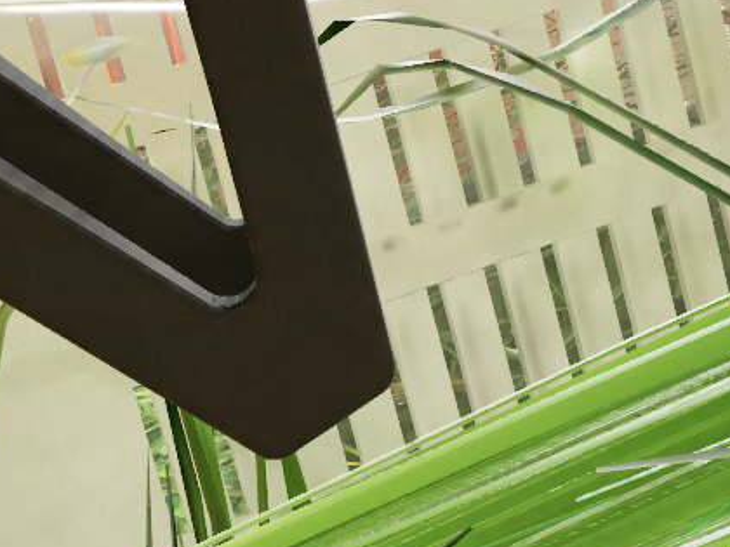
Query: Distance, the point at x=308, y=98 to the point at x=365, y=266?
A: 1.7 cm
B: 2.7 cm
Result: A
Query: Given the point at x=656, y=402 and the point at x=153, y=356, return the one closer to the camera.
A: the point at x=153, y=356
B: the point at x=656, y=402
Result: A
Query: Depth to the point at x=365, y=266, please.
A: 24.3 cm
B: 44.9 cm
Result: A
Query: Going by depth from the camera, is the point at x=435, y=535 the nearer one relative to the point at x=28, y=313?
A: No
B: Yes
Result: A
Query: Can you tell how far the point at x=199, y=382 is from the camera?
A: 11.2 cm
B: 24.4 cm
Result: B
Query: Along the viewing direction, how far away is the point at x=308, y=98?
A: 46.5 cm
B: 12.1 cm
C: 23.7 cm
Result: C
